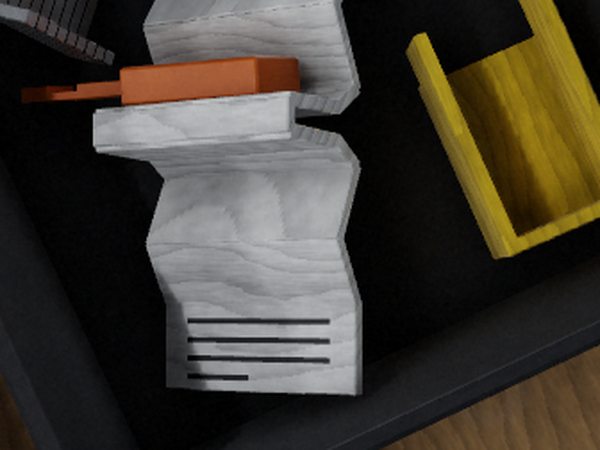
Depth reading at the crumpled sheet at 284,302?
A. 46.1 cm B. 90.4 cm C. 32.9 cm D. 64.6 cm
C
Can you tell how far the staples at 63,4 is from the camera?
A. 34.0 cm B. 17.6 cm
A
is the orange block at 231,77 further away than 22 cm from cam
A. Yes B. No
A
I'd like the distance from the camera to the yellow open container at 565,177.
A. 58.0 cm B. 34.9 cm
B
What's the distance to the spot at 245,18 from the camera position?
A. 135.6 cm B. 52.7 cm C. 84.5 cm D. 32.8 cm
D
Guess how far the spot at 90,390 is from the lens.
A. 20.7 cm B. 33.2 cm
B
